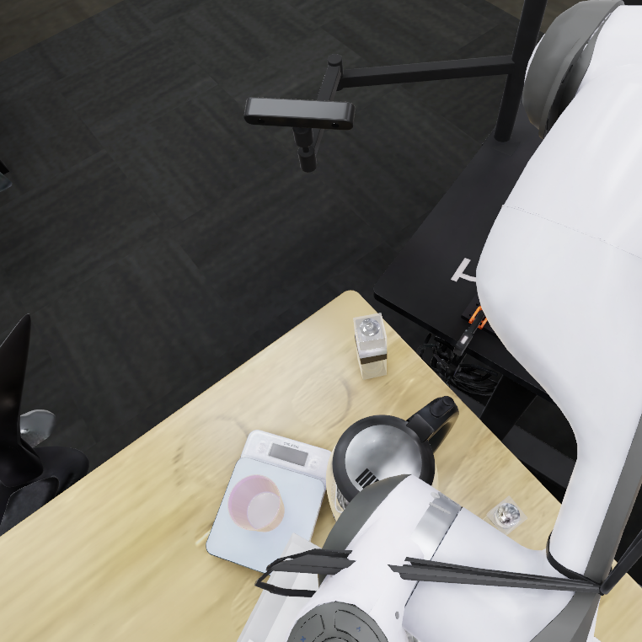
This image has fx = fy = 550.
Quick check: width of the pink translucent cup at (268, 509)? Measure in millimetres. Number only.
76
Length of the straight line joining the pink translucent cup at (268, 509) and the tall clear container at (374, 334)? Measure in millimetres. Number only.
313
Please tell me the depth of the pink translucent cup at (268, 509) as seen from the camera. Measure in millimetres. Number only.
837
